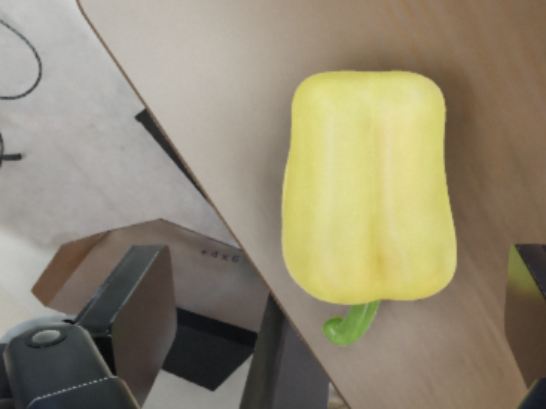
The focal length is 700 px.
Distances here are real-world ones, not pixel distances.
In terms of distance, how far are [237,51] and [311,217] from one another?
0.057 metres

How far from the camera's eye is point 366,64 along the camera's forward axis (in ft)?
0.631

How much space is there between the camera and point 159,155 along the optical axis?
97.3cm

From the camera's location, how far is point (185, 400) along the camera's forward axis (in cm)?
111.6

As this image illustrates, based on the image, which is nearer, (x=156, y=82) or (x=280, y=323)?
(x=156, y=82)

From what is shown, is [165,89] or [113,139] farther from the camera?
[113,139]

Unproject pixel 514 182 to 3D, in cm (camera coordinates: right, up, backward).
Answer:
(7.0, 0.6, -19.9)

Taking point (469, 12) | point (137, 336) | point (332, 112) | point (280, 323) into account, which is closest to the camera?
point (137, 336)

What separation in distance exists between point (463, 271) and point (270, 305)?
647 mm

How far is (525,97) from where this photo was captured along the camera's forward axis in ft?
0.624

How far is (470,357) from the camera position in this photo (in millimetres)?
221

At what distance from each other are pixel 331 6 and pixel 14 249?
95.0cm

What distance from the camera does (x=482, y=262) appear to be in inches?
8.22

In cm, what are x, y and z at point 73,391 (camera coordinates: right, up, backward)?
(-2.4, -2.3, -8.9)

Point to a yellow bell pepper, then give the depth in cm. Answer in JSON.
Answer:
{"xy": [363, 210], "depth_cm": 16.4}

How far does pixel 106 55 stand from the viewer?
93.2 centimetres

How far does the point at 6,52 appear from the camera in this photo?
3.107 ft

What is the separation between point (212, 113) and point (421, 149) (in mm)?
66
